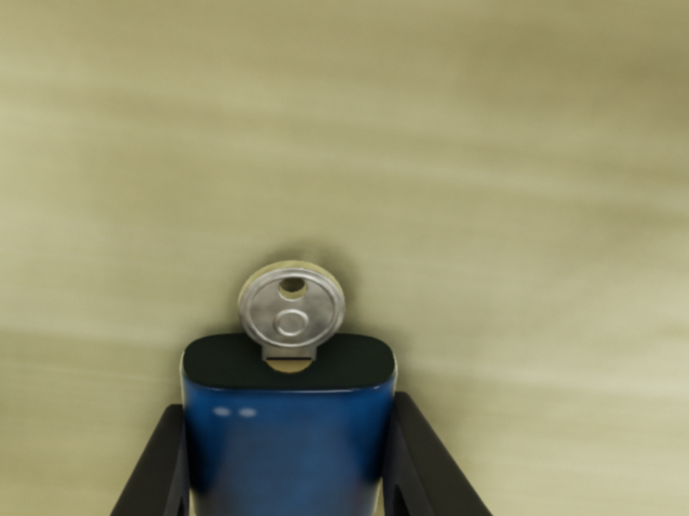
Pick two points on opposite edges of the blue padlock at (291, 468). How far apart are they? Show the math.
Real size ≈ 3.3 cm
Edge pixels: (188, 468), (382, 468)
Size in the image = 382 − 188 = 194 px
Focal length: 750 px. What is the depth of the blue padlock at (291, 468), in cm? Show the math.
Distance = focal length × real size ÷ size in the image = 750 × 3.3 ÷ 194 = 12.8 cm
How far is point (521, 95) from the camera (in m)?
0.100
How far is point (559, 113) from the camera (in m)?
0.102
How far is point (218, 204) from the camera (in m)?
0.110
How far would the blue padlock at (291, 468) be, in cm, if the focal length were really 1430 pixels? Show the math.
Distance = focal length × real size ÷ size in the image = 1430 × 3.3 ÷ 194 = 24.3 cm
